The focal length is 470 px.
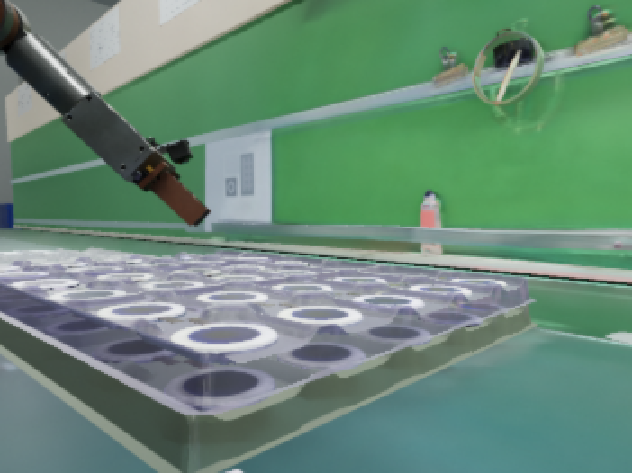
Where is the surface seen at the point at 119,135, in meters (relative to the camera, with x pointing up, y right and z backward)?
(0.101, -0.198, -0.488)

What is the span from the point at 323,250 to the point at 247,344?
0.790 meters

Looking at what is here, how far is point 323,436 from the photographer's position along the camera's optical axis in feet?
0.550

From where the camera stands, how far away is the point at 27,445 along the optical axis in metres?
0.162

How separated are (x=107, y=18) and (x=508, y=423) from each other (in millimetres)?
1984

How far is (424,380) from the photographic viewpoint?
22.7 cm

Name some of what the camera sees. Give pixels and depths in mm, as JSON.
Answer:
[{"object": "bar", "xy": [562, 56], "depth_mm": 620}, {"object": "black clip", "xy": [506, 58], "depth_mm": 665}, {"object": "pocket tray", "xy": [161, 427], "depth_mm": 153}]

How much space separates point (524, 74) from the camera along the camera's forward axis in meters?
0.656

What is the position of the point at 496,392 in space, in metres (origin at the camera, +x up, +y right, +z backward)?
(-0.073, 0.084, -0.210)

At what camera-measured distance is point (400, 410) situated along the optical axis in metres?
0.190

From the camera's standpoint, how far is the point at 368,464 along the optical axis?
0.482 ft

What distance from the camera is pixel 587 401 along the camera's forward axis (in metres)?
0.199

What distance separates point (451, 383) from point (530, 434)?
56 mm

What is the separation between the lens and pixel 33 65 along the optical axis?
52.2 cm
